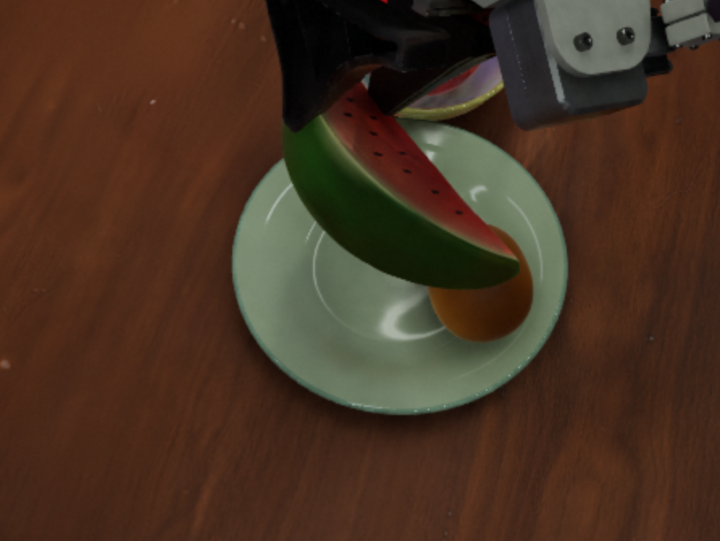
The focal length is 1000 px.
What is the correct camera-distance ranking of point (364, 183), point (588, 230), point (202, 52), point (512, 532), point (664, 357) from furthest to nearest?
point (202, 52) → point (588, 230) → point (664, 357) → point (512, 532) → point (364, 183)

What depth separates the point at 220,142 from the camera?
0.624 m

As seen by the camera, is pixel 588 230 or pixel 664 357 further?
pixel 588 230

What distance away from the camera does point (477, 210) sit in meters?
0.587

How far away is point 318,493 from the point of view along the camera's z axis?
0.523 m

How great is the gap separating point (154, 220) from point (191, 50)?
13.1 centimetres

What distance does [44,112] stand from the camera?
636mm

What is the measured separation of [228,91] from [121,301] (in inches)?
6.25

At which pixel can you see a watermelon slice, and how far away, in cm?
[381, 181], 41.6 cm

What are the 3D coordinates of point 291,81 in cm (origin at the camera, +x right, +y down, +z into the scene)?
(-3.0, -8.3, 43.9)

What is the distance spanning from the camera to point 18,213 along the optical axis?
0.602 m

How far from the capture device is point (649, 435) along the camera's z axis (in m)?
0.536

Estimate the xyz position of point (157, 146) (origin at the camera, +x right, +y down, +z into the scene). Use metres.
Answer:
(-0.127, -0.078, 0.623)

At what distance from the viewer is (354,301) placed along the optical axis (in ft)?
1.848

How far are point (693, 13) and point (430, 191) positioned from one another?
149mm

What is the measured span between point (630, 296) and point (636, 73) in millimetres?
268

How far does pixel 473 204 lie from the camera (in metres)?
0.588

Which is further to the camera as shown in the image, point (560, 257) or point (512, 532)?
point (560, 257)
